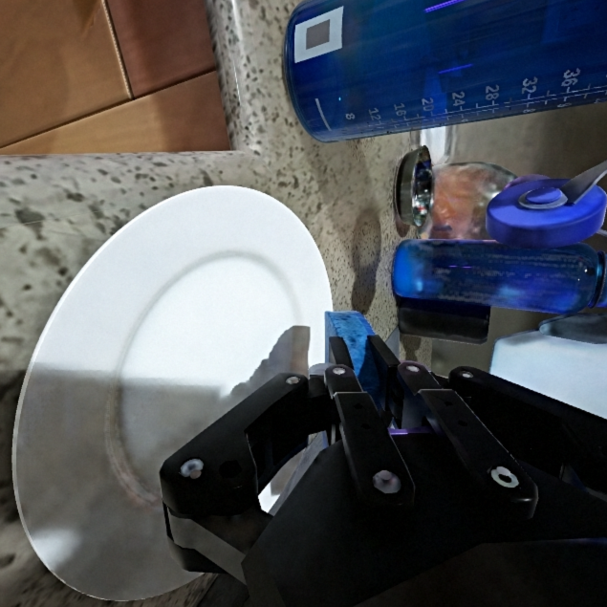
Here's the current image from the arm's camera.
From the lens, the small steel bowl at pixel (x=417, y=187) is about 51cm away.
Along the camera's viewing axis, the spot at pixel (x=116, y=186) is 14cm out.
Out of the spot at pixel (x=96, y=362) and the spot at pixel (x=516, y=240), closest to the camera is the spot at pixel (x=96, y=362).
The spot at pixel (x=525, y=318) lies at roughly 73cm from the camera.
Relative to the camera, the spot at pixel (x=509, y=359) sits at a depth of 44cm.
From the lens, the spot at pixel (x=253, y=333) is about 22cm away.
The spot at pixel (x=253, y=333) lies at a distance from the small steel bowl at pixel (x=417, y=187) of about 42cm.
